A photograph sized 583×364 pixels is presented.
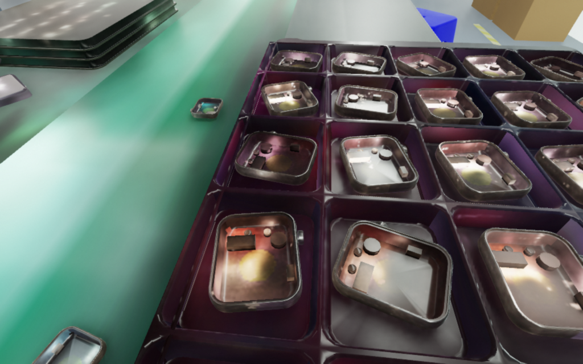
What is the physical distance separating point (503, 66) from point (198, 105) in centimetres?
36.7

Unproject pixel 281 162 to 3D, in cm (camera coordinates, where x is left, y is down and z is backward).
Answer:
(0.6, -1.2, -18.3)

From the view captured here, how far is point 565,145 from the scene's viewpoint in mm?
180

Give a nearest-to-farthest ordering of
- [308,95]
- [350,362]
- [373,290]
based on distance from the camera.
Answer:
1. [350,362]
2. [373,290]
3. [308,95]

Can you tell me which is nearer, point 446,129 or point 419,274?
point 419,274

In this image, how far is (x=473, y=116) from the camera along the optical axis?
213 millimetres

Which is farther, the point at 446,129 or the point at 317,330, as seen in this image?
the point at 446,129

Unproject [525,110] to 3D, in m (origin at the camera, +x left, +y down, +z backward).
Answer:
(-0.179, -0.055, -0.226)

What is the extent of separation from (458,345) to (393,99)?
0.571 feet

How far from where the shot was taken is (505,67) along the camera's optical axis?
0.27m

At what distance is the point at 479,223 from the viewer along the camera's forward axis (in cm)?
14.6

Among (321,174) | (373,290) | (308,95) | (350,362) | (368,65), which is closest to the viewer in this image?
(350,362)

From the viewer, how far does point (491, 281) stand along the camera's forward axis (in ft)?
0.42

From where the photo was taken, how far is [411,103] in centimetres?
23.6

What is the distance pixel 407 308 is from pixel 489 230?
5.5cm

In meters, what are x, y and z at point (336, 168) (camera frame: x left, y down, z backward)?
(-0.028, -0.009, -0.181)

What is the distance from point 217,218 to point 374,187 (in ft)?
0.28

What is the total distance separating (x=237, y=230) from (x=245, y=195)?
0.02 metres

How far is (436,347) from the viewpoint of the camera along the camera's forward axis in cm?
10.9

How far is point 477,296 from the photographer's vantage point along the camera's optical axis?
4.34 inches

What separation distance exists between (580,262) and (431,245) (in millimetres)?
59

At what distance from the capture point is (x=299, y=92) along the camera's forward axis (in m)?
0.24

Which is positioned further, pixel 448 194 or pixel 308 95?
pixel 308 95
